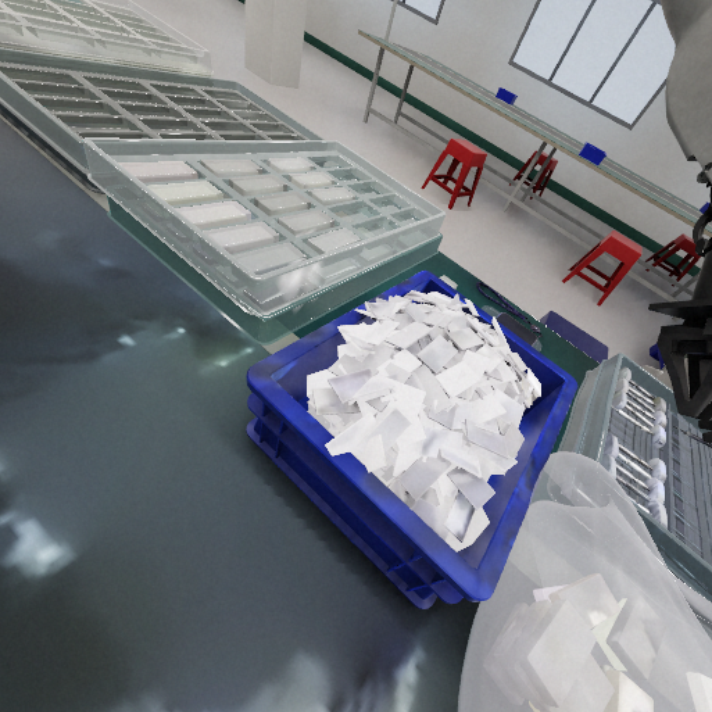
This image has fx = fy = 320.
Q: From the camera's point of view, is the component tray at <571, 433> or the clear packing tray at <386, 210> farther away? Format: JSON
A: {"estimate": "clear packing tray"}
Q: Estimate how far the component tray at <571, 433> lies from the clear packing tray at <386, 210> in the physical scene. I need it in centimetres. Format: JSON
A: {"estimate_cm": 48.5}
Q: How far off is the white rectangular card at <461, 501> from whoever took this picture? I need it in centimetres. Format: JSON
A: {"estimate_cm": 22.0}
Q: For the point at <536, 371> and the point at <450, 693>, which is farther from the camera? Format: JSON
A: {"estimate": "point at <536, 371>"}
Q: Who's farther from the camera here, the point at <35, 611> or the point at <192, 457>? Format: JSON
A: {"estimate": "point at <192, 457>"}
